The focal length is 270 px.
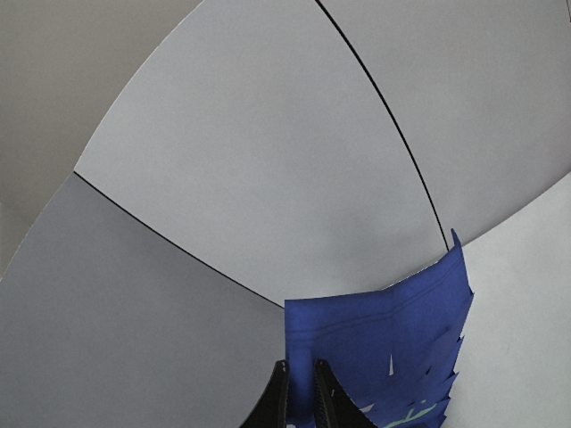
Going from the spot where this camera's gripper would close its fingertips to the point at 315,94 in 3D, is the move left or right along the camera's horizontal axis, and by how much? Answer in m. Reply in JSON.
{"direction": "right", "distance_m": 0.026}

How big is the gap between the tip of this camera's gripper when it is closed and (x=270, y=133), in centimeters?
26.5

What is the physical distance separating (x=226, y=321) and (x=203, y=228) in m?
0.171

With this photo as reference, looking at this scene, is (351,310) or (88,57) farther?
(88,57)

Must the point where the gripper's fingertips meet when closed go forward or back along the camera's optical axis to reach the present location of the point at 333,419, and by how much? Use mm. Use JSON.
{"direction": "back", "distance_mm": 44}

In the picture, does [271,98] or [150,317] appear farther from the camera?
[150,317]

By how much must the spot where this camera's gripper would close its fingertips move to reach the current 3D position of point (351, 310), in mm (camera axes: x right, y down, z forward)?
(31, -21, 30)

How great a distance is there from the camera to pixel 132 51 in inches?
27.36

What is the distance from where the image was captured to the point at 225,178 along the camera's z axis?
0.353 m

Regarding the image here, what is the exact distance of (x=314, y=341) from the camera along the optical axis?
121 millimetres

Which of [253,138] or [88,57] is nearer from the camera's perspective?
[253,138]

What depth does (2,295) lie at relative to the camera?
0.525 feet

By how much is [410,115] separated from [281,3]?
0.207m

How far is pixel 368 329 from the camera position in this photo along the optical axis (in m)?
0.149

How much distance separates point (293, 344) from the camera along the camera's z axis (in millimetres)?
118

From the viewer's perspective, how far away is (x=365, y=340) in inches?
5.80

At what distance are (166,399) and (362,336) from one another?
28.9cm

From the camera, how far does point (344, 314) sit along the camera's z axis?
0.143 m

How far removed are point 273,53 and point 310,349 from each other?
0.882 ft

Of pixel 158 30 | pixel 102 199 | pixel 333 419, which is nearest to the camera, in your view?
pixel 333 419

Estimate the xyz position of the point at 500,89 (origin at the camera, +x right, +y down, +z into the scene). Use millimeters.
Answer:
(308, -179, 269)

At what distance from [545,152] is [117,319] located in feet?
2.542

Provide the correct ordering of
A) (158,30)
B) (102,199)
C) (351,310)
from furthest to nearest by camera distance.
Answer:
(158,30) → (102,199) → (351,310)

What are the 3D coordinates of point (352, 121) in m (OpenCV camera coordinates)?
(0.082, -0.113, 0.308)

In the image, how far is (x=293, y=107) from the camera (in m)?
0.292

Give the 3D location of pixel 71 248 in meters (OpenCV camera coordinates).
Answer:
(-0.277, 0.044, 0.268)

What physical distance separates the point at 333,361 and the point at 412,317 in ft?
0.257
